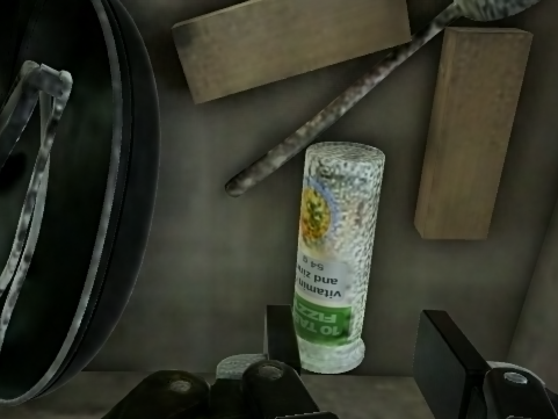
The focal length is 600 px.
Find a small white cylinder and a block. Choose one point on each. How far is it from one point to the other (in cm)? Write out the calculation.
Small white cylinder: at (331, 261), depth ≈ 21.9 cm
Block: at (463, 89), depth ≈ 20.4 cm
Difference in the image plane ≈ 7.3 cm
Depth difference = 21.9 - 20.4 = 1.5 cm
Straight-line distance = √(difference in the image plane² + depth difference²) = √(7.3² + 1.5²) = 7.5 cm
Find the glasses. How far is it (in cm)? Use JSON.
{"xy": [58, 84], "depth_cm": 17.5}
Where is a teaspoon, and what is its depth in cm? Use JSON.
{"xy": [472, 8], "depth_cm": 20.2}
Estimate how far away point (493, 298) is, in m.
0.265
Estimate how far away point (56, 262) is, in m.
0.246
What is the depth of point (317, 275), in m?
0.224
